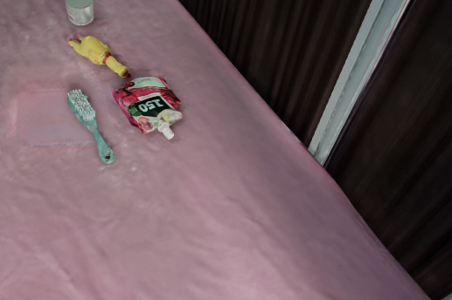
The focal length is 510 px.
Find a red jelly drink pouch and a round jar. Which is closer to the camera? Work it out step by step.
Red jelly drink pouch: pixel (138, 97), depth ≈ 87.6 cm
Round jar: pixel (81, 6), depth ≈ 98.7 cm
Comparison: 87.6 < 98.7
Answer: red jelly drink pouch
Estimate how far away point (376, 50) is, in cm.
72.5
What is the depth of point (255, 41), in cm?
102.4
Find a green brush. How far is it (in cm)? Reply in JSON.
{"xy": [77, 104], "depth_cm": 87.4}
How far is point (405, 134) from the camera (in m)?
0.799
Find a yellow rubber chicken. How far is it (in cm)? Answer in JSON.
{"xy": [93, 44], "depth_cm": 93.7}
